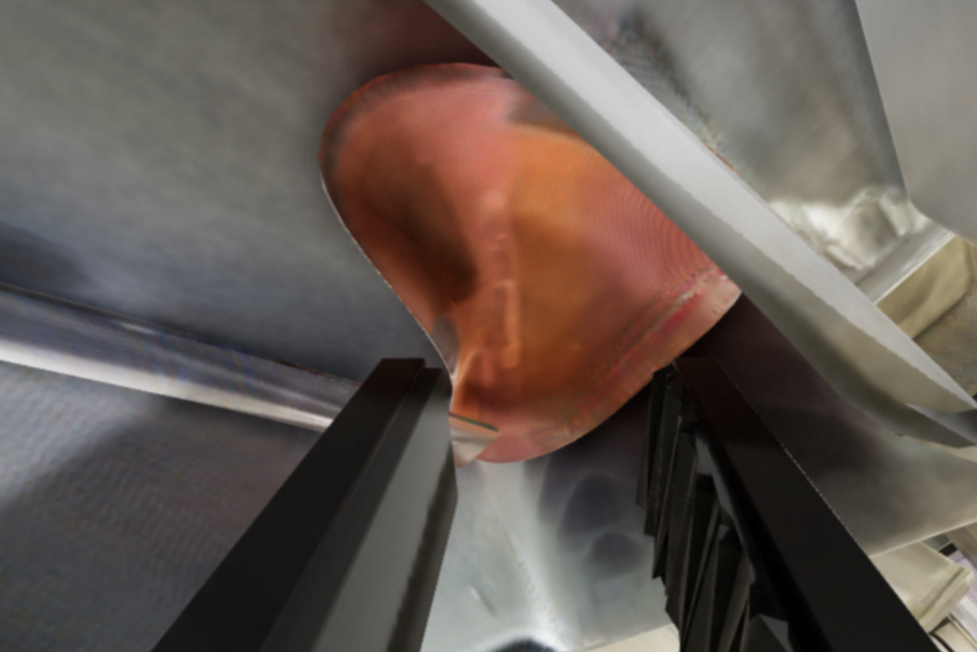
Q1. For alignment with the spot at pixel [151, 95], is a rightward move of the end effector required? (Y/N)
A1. N

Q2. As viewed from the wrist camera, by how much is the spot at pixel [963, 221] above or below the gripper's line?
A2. up by 0.012 m

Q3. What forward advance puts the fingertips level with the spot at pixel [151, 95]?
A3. 0.032 m

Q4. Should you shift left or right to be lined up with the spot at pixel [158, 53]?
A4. left

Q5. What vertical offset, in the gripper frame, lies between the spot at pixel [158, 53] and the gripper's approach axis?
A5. up by 0.057 m

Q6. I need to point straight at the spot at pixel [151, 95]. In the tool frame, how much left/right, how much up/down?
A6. left by 0.072 m / up by 0.051 m

